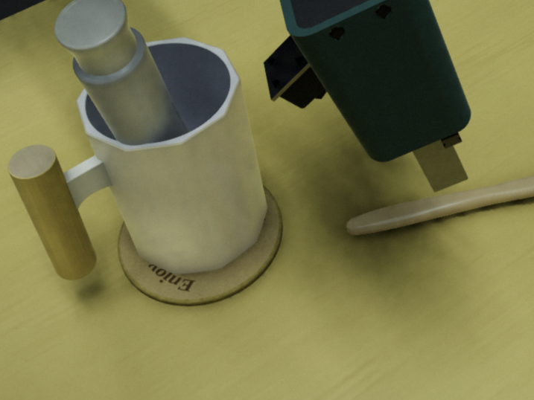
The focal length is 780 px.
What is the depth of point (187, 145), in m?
0.37
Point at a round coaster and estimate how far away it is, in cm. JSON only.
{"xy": [212, 285], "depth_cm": 43.6}
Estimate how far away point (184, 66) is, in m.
0.43
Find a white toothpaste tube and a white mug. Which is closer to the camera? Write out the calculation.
White toothpaste tube: pixel (129, 102), depth ≈ 34.4 cm
White mug: pixel (170, 200), depth ≈ 39.5 cm
Depths: 34.4 < 39.5
Closer: white toothpaste tube
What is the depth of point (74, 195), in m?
0.39
